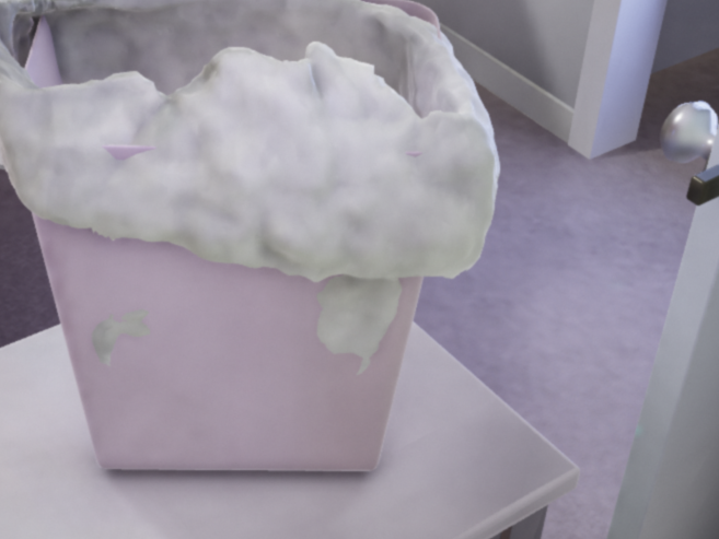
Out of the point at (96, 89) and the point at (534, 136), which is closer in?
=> the point at (96, 89)
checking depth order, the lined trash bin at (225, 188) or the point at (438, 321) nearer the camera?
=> the lined trash bin at (225, 188)
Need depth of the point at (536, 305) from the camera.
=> 2082 mm
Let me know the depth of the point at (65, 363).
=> 921 mm
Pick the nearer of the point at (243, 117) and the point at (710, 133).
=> the point at (243, 117)
